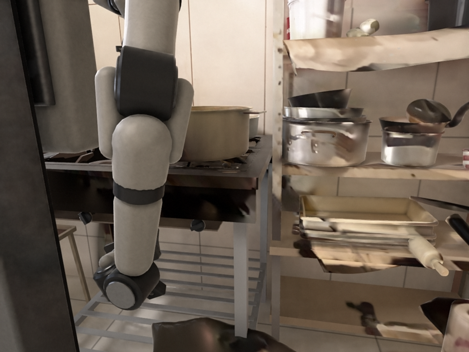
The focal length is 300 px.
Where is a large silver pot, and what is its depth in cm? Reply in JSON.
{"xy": [309, 147], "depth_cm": 96.3}
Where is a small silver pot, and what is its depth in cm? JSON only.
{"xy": [417, 151], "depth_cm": 93.8}
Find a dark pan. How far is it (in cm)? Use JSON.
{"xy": [437, 114], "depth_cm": 94.3}
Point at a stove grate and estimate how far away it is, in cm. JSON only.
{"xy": [68, 155], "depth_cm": 90.1}
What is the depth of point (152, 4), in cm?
39.3
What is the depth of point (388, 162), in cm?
100.6
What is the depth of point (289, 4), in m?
1.013
